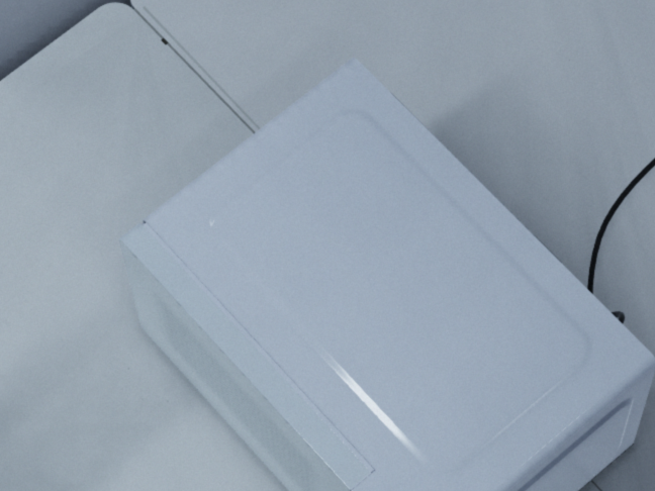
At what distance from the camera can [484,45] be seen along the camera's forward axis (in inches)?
103.17

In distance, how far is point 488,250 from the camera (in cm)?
223.2

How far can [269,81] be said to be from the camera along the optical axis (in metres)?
2.608

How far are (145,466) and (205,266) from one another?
0.965ft

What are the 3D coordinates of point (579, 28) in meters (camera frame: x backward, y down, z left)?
(-2.627, -0.251, -0.292)

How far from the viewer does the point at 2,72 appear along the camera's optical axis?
8.749ft

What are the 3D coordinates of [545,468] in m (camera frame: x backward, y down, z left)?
(-2.181, 0.214, -0.210)

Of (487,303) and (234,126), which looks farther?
(234,126)

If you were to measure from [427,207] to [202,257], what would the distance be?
0.228 metres

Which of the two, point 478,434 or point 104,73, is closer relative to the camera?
point 478,434

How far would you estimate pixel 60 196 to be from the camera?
2554 mm

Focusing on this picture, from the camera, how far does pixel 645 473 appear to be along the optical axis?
2.403 metres

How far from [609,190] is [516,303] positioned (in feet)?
1.237

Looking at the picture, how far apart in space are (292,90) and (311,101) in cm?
29.8

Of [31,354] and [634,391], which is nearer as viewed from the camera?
[634,391]

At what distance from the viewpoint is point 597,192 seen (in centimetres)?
254.0

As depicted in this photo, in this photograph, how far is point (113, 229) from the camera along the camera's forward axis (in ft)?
8.318
